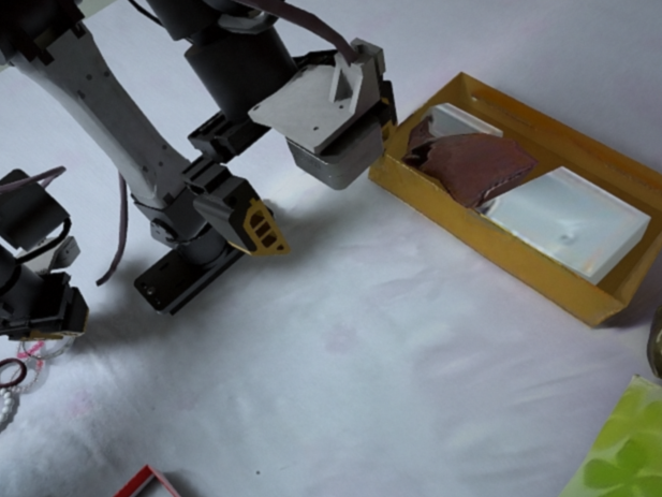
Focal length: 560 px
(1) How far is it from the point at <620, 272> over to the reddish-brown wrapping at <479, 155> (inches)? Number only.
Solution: 8.7
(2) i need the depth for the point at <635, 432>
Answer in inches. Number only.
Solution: 20.0
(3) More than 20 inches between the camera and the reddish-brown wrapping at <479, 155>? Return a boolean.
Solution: true
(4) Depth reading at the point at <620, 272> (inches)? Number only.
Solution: 26.0
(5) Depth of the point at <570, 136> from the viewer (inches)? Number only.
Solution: 29.1
